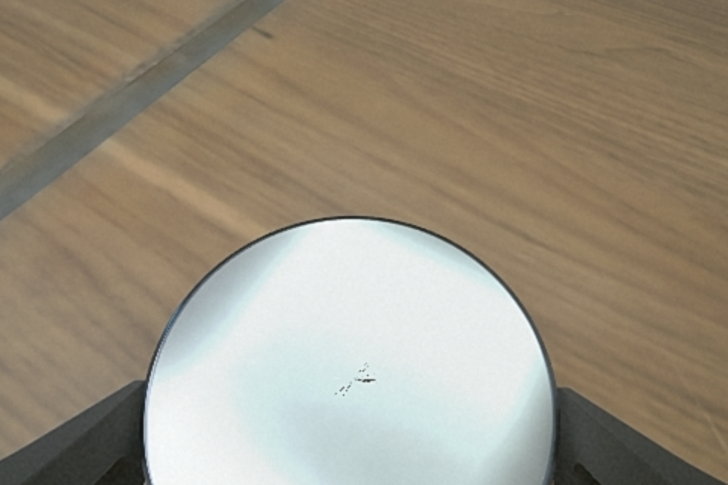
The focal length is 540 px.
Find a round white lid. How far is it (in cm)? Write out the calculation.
Position in the image: (426, 440)
Opposite edges: (140, 407), (558, 407)
Apparent size = 558 - 140 = 418 px
Real size ≈ 8.1 cm
Depth = focal length · real size / apparent size = 540 · 8.1 / 418 = 10.5 cm
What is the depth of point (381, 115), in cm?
20.4
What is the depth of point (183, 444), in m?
0.100
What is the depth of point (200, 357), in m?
0.110
